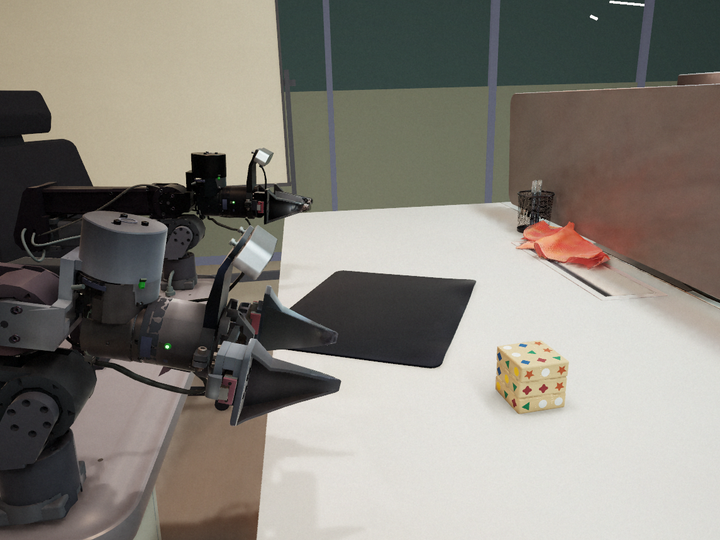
Input: Could you figure out which of the wooden cube located at (523, 369) and pixel (158, 385) is farther away?
(a) pixel (158, 385)
(b) the wooden cube located at (523, 369)
Output: (b) the wooden cube located at (523, 369)
Input: From the camera's point of view, is pixel (6, 241) more than 200 cm away?
(a) Yes
(b) No
Output: (b) No
Input: Ranking the orange cloth located at (557, 242) and the black mesh pen holder located at (519, 228) by distance from the camera, which comes out farther?
(a) the orange cloth
(b) the black mesh pen holder
Output: (b) the black mesh pen holder
Input: i need the depth for pixel (592, 248)
(a) 527.9 cm
(b) 113.8 cm
(c) 316.6 cm
(d) 189.8 cm
Output: (b) 113.8 cm
Input: The wooden cube located at (523, 369) to pixel (126, 231), how far?
(a) 41.1 cm
(b) 174.3 cm
(c) 84.6 cm
(d) 19.9 cm
Output: (a) 41.1 cm
Input: What's the straight distance from the orange cloth located at (557, 242) over to pixel (6, 241)?
(a) 156.2 cm
(b) 77.4 cm
Output: (a) 156.2 cm
Input: Is the camera more than 60 cm away from pixel (105, 212)?
(a) Yes
(b) No
Output: (b) No
Input: What is the distance between the camera and pixel (573, 156)?
(a) 124.8 cm
(b) 78.3 cm
Output: (a) 124.8 cm
